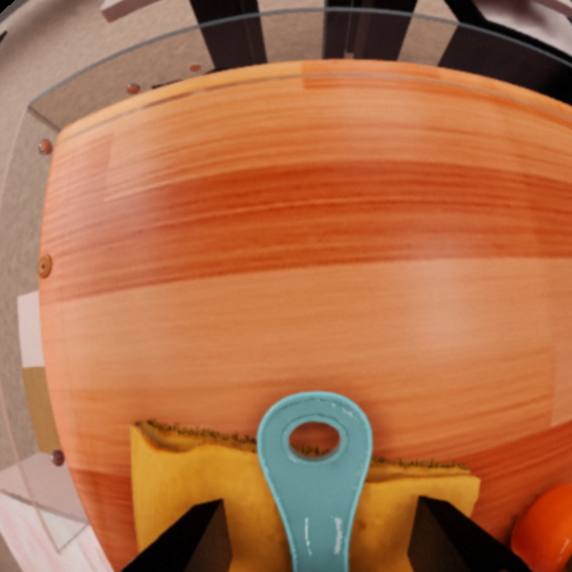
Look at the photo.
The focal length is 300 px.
### Calculate the tool-frame translation, excluding approach, that aligns the gripper with the point at column 178, row 442. Report lengths in meters.
left by 0.043 meters / up by 0.025 meters

### Between the point at column 519, row 521 and the point at column 227, row 3, which sits closer to the tool tip?
the point at column 519, row 521

### How far ahead along the tool axis is the point at column 178, row 442 from the TCP? Report lengths in meters.
0.008 meters

